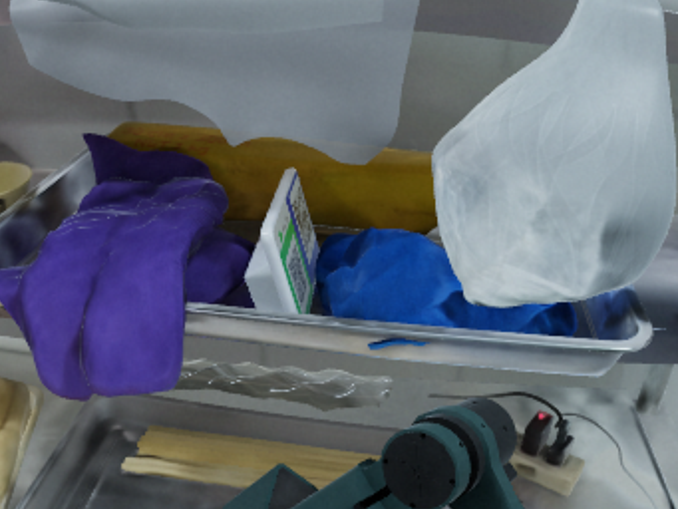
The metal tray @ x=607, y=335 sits 51.9 centimeters from the camera.
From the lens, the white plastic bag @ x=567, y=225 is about 41.6 centimeters away.
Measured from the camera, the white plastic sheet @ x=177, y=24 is 40.8 centimeters away.
